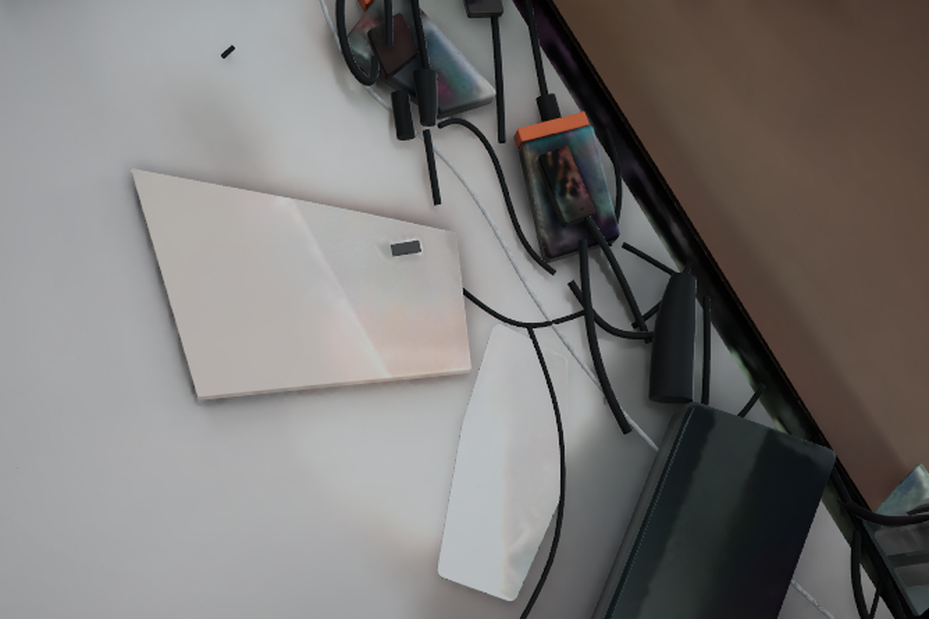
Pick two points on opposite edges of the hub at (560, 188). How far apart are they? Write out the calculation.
Physical size ≈ 5.1 cm
Opposite edges: (528, 196), (606, 177)
Size in pixels = √((606 - 528)² + (196 - 177)²) = 80 px
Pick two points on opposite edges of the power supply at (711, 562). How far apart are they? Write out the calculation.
Physical size ≈ 10.0 cm
Opposite edges: (626, 530), (786, 590)
Size in pixels = √((786 - 626)² + (590 - 530)²) = 171 px
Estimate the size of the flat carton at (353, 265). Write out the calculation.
Physical size ≈ 18.4 cm
Opposite edges: (164, 284), (458, 255)
Size in pixels = √((458 - 164)² + (284 - 255)²) = 295 px
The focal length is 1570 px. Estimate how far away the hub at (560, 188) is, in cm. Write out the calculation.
Distance = focal length × physical size / size in pixels = 1570 × 5.1 / 80 = 100.1 cm
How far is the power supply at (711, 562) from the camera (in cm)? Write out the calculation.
Distance = focal length × physical size / size in pixels = 1570 × 10.0 / 171 = 91.8 cm
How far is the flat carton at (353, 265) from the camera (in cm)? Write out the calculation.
Distance = focal length × physical size / size in pixels = 1570 × 18.4 / 295 = 97.9 cm
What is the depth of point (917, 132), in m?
1.04
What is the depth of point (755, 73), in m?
1.03
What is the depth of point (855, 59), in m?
1.04
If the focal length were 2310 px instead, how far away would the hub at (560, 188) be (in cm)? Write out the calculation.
Distance = focal length × physical size / size in pixels = 2310 × 5.1 / 80 = 147.3 cm
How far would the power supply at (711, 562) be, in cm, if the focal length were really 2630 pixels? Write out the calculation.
Distance = focal length × physical size / size in pixels = 2630 × 10.0 / 171 = 153.8 cm
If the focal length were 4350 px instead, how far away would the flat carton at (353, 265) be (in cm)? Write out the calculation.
Distance = focal length × physical size / size in pixels = 4350 × 18.4 / 295 = 271.3 cm
